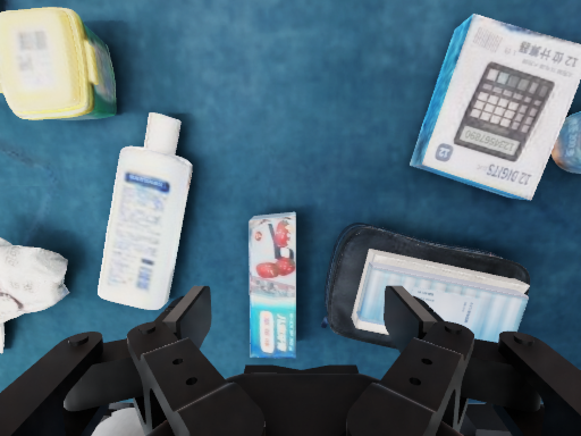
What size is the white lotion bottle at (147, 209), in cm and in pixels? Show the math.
Real size ≈ 16.8 cm
Opposite edges: (129, 305), (158, 152)
Apparent size = √((158 − 129)² + (305 − 152)²) = 156 px
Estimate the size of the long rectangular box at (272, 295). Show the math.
Real size ≈ 15.9 cm
Opposite edges: (272, 214), (272, 357)
Apparent size = 357 − 214 = 143 px
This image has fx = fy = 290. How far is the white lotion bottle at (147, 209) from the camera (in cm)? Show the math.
Distance from the camera = focal length × real size ÷ apparent size = 290 × 16.8 ÷ 156 = 31.2 cm
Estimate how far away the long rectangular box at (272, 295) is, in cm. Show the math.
Distance from the camera = focal length × real size ÷ apparent size = 290 × 15.9 ÷ 143 = 32.2 cm
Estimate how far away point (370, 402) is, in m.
0.06
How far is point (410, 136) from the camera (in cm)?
31.5
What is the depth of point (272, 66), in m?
0.31
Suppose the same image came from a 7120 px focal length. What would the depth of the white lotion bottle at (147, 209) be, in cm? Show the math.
Distance from the camera = focal length × real size ÷ apparent size = 7120 × 16.8 ÷ 156 = 766.8 cm
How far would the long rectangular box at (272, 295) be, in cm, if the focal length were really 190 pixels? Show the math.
Distance from the camera = focal length × real size ÷ apparent size = 190 × 15.9 ÷ 143 = 21.1 cm
